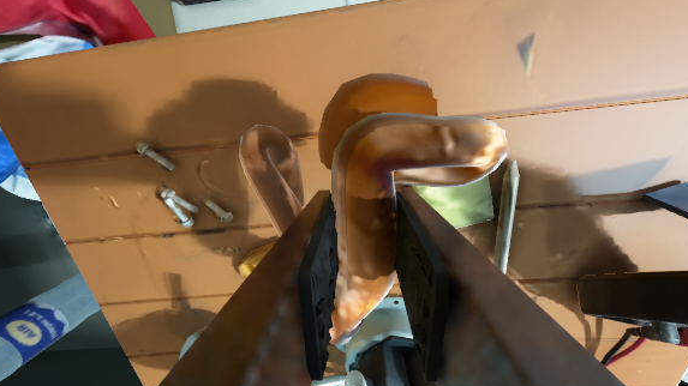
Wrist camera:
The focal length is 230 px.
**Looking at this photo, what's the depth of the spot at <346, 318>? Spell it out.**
Eight centimetres

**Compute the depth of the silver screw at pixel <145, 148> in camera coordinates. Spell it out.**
Fourteen centimetres

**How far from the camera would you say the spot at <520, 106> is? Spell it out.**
Twelve centimetres

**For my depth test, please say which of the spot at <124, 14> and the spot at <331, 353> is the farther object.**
The spot at <124, 14>

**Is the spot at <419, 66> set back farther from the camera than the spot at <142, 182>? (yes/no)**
No

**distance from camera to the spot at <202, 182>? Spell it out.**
Fifteen centimetres

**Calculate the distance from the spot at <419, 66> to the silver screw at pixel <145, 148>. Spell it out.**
Sixteen centimetres

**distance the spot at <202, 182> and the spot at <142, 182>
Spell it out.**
Four centimetres

